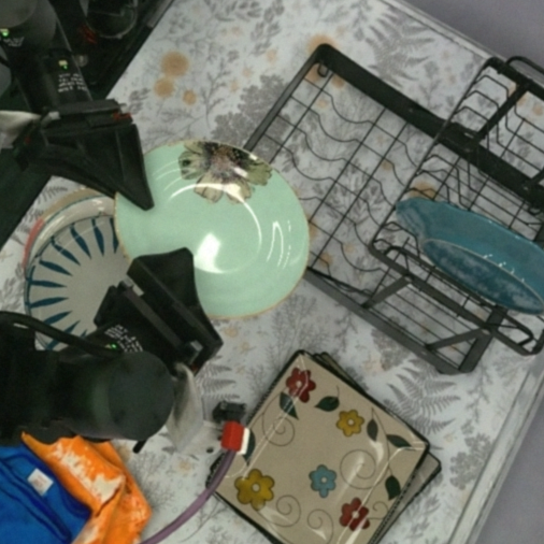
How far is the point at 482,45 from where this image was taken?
3.654ft

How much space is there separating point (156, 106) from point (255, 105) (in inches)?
5.59

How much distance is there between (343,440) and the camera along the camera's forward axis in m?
0.868

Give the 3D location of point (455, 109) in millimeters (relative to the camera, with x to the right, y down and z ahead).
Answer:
(197, -175, 748)

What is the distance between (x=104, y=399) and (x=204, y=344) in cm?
13.2

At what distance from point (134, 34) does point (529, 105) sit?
60.0cm

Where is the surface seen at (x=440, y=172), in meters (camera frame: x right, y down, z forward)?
(0.244, -0.144, 1.006)

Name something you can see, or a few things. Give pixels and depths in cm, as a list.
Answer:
- black dish rack [472, 146]: 94.1 cm
- square floral plate [357, 455]: 86.7 cm
- blue plate [443, 229]: 62.5 cm

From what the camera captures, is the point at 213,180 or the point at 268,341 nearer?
the point at 213,180

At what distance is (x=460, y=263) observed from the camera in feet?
2.200

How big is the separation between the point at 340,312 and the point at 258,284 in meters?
0.297

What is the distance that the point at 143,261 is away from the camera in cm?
56.5

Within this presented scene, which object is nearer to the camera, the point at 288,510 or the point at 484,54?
the point at 288,510

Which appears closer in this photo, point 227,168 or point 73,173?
point 73,173

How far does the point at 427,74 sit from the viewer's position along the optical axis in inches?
40.96

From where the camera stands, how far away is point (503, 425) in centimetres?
95.1

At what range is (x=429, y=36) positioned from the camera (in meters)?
1.056

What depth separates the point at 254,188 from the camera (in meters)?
0.716
